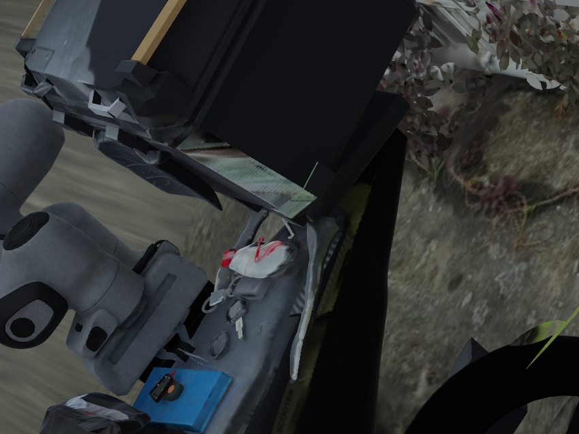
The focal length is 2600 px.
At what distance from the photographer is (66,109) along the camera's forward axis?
11.158 feet

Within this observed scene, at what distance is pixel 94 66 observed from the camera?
10.554ft

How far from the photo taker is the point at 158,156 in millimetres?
3225

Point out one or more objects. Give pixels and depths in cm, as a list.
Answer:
- dark grey oval disc [218, 344]: 343.1 cm
- white bottle [273, 262]: 338.1 cm
- key [233, 310]: 343.5 cm
- keyring [216, 296]: 349.6 cm

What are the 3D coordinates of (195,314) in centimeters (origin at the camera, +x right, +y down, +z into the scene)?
(-13.4, 13.8, 367.8)

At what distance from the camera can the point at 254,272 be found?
338.8cm

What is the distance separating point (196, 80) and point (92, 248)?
1.129 feet

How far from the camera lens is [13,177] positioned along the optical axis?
353.8cm

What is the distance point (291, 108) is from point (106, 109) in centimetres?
22.6

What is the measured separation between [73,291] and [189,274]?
0.546 ft

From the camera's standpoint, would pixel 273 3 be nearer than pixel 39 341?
Yes

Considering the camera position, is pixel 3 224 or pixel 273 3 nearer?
pixel 273 3

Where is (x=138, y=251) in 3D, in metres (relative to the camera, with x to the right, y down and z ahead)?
(-0.214, 0.050, 3.680)

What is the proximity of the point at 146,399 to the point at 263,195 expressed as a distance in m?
0.400

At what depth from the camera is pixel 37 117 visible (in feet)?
11.657

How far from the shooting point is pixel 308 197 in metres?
3.205

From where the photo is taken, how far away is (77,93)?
129.59 inches

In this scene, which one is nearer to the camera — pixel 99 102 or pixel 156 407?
pixel 99 102
